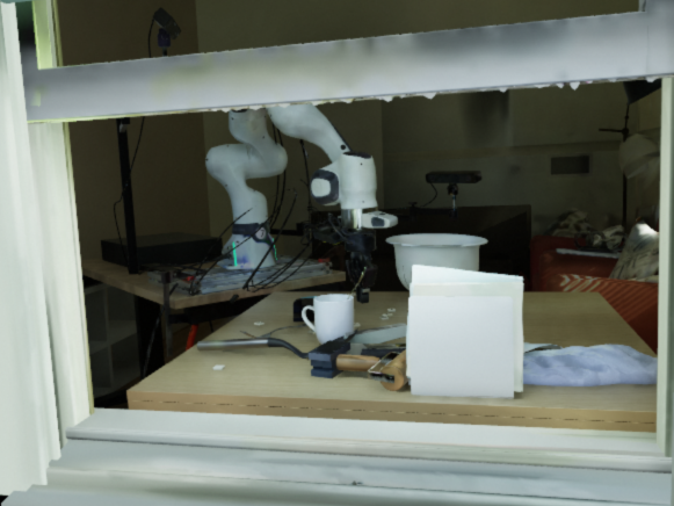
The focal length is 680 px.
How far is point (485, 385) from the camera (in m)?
1.049
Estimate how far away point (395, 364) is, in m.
1.100
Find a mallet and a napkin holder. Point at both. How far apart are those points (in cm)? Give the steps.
Mallet: at (335, 355), depth ≈ 118.6 cm
Napkin holder: at (482, 339), depth ≈ 103.9 cm
Offset across the image ≈ 22.2 cm
Depth offset = 118.6 − 103.9 = 14.7 cm
Distance = √(offset across the image² + depth offset²) = √(22.2² + 14.7²) = 26.6 cm
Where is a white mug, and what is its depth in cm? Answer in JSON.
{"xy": [334, 311], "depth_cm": 134.5}
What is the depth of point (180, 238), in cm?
279.1
